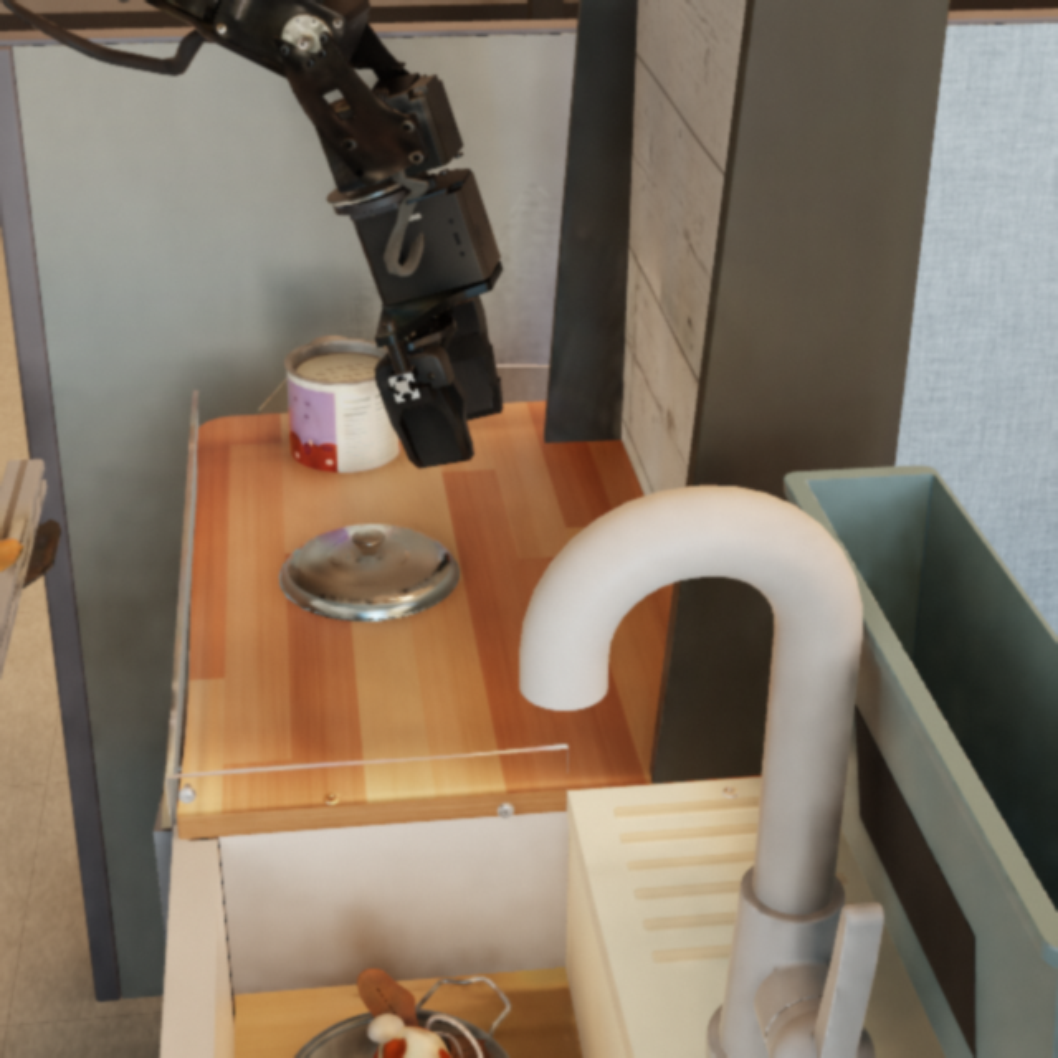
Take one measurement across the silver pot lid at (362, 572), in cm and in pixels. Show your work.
Real size: about 9.0 cm
Edge pixels: (279, 572), (459, 572)
Apparent size = 459 - 279 = 180 px
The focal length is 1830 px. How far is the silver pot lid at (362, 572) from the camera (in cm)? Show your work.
Distance = focal length * real size / apparent size = 1830 * 9.0 / 180 = 91.5 cm
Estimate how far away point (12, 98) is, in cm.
111.2
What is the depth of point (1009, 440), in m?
1.303
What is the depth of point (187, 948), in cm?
70.0
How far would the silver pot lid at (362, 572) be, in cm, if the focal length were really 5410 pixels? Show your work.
Distance = focal length * real size / apparent size = 5410 * 9.0 / 180 = 270.5 cm
